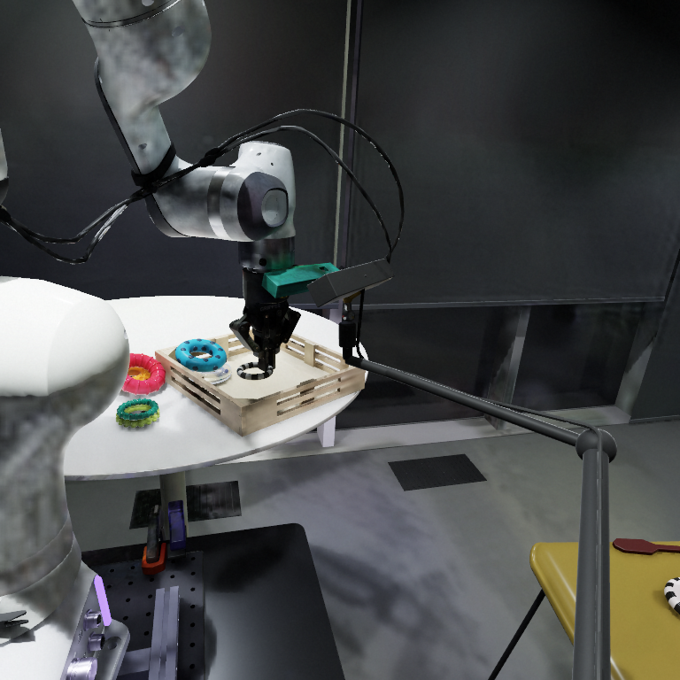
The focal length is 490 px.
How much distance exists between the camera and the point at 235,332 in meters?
0.783

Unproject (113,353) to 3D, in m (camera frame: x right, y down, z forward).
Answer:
(-0.159, 0.010, 0.348)

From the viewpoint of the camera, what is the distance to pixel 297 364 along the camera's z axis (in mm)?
1059

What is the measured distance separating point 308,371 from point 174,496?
493 mm

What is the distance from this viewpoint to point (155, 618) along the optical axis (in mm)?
559

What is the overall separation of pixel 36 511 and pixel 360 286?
1.339 ft

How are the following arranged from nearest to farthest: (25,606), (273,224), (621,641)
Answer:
1. (25,606)
2. (273,224)
3. (621,641)

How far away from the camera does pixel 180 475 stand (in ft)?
3.919

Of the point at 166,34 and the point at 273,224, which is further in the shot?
the point at 273,224

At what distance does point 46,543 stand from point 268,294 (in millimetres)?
449

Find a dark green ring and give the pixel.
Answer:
(148, 403)

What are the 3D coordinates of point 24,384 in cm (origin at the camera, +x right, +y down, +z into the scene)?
(-19.9, 2.8, 31.1)

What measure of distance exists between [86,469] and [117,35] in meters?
0.535

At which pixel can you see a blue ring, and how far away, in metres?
(204, 364), 0.930 metres

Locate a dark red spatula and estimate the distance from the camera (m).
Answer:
(620,543), 1.036 m

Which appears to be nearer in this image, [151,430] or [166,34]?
[166,34]

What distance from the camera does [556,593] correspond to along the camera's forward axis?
3.064 ft

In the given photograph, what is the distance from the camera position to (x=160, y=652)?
0.527m

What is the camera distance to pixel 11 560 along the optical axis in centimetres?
39.1

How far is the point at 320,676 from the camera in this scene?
54.8 cm
